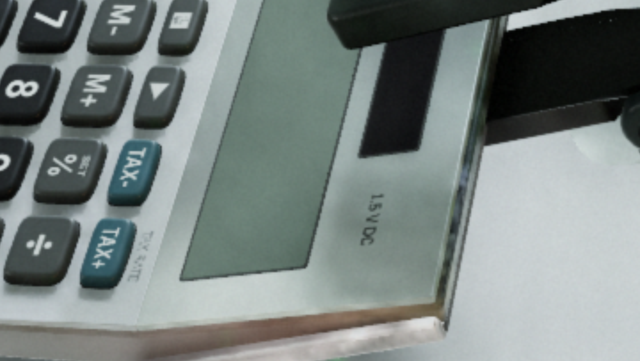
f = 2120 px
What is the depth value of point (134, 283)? 351 millimeters
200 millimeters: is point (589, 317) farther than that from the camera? yes
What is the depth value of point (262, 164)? 359 millimeters
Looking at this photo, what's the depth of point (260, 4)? 389 millimeters
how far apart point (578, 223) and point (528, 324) 26 millimeters
